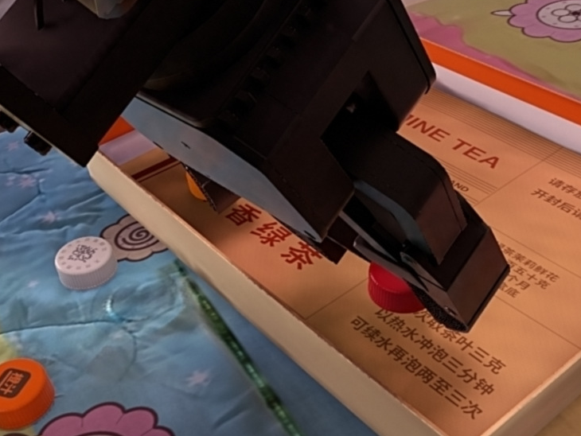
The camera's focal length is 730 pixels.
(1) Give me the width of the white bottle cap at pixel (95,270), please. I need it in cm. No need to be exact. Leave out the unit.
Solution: 3
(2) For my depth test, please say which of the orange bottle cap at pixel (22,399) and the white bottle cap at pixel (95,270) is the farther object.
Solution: white bottle cap
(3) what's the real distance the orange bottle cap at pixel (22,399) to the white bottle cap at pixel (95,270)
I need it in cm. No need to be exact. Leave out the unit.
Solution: 8
